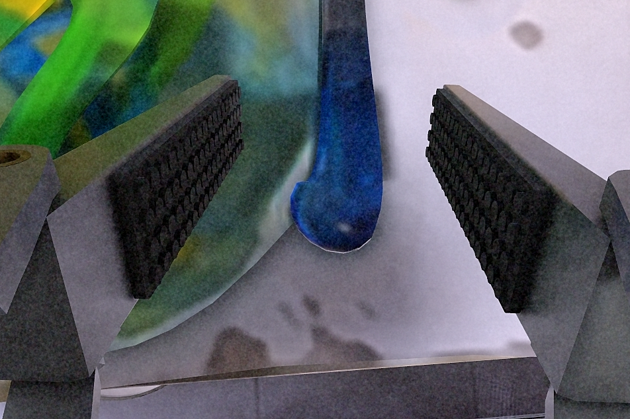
1. Give me the fingertip distance to the point at (204, 297).
3.3 inches.
2. How far should you strafe to line up with the point at (321, 114)?
0.3 inches to the left.
3. Measure how far the point at (1, 23) sits above or below the gripper's centerline in the wrist view.
0.8 inches up.
